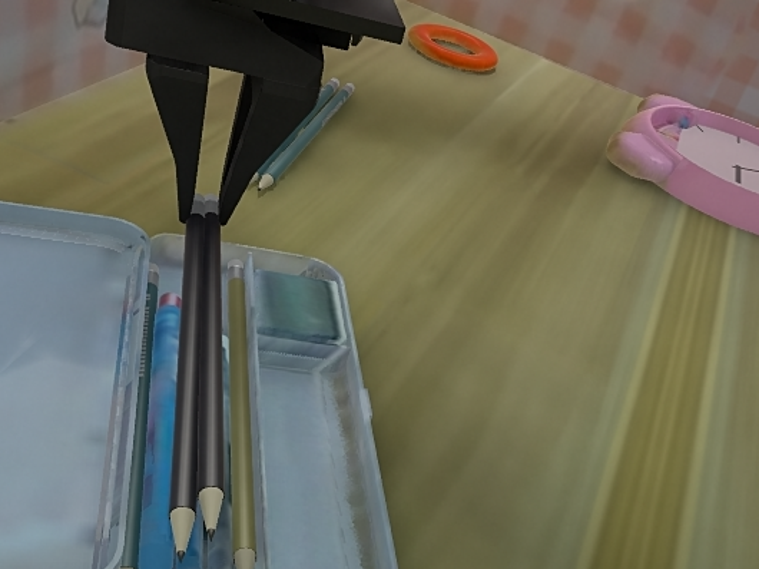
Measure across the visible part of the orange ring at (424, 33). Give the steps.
Actual span ≈ 7.5 cm
Edge pixels: (409, 29), (496, 64)
Span in pixels = √((496 − 409)² + (64 − 29)²) = 94 px
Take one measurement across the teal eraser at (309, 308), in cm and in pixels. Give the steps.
Actual span ≈ 3.7 cm
Edge pixels: (254, 300), (342, 313)
Span in pixels = √((342 − 254)² + (313 − 300)²) = 89 px
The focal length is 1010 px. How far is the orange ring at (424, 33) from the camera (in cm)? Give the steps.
Distance = focal length × actual span / span in pixels = 1010 × 7.5 / 94 = 80.6 cm
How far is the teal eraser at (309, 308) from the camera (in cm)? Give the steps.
Distance = focal length × actual span / span in pixels = 1010 × 3.7 / 89 = 42.0 cm
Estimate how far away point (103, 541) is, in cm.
30.1
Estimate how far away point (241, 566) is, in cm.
31.0
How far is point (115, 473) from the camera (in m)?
0.323
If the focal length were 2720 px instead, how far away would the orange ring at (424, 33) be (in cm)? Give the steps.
Distance = focal length × actual span / span in pixels = 2720 × 7.5 / 94 = 217.0 cm
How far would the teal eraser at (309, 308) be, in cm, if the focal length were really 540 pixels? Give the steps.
Distance = focal length × actual span / span in pixels = 540 × 3.7 / 89 = 22.4 cm
